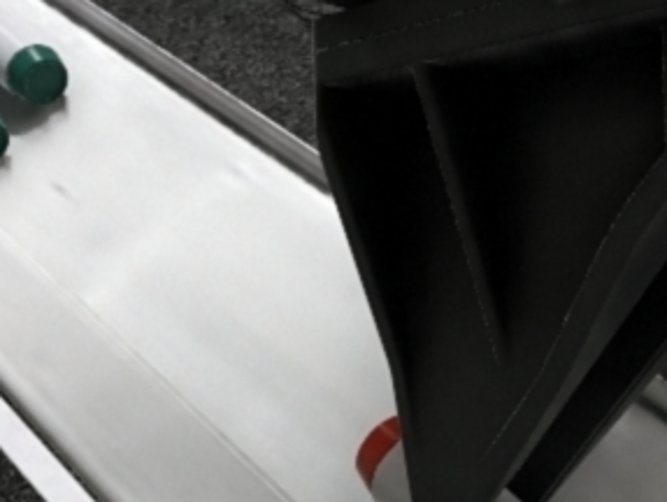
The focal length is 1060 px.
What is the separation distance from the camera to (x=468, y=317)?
171mm

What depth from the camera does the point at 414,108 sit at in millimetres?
177

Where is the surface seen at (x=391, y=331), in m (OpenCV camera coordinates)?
(0.010, 0.014, 0.178)

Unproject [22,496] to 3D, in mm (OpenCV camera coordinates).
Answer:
(-298, 237, 1053)

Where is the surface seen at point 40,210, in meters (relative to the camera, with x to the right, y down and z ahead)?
(-0.081, -0.011, 0.305)

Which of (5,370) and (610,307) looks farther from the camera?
(5,370)

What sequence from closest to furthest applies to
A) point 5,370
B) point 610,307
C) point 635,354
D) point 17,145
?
point 610,307 < point 635,354 < point 5,370 < point 17,145

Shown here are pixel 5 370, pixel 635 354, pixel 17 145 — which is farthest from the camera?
pixel 17 145

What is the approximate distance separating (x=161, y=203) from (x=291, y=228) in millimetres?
40

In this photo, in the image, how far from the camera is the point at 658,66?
143mm

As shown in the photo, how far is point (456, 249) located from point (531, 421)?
0.100 ft

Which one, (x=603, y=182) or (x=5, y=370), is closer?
(x=603, y=182)

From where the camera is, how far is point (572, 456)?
182 millimetres

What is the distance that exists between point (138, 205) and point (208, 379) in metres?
0.066

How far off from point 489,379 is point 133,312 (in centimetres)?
12.8

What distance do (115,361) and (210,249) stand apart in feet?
0.196

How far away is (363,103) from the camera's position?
0.578 feet

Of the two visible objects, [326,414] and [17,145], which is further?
[17,145]

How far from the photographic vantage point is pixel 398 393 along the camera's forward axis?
181mm

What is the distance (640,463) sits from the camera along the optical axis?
21.4 cm

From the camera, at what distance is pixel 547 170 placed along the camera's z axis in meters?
0.158

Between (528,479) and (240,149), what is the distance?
14.7 centimetres

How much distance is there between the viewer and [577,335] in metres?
0.150
